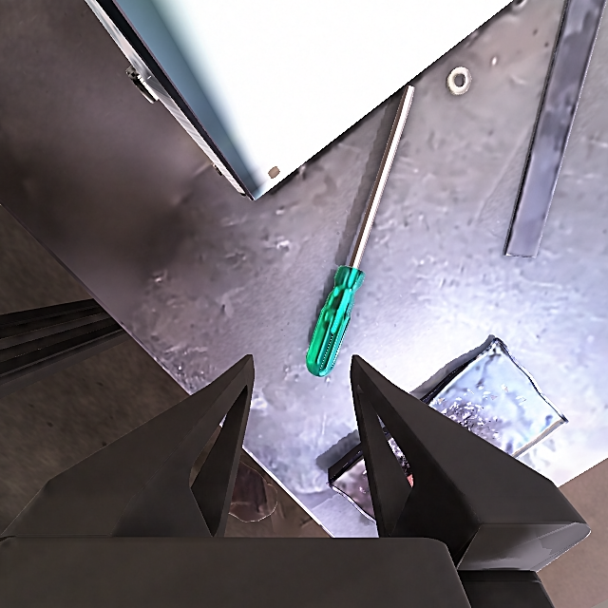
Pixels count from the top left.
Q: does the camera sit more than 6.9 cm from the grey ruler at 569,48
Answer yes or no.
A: yes
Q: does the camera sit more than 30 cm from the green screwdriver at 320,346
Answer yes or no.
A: no
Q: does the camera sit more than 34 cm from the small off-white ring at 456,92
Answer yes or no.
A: no
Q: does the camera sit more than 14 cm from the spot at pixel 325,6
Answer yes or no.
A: no
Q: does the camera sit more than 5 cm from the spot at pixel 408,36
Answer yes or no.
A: yes
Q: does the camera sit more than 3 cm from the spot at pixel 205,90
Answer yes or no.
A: yes
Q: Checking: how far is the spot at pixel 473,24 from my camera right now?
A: 14.8 cm
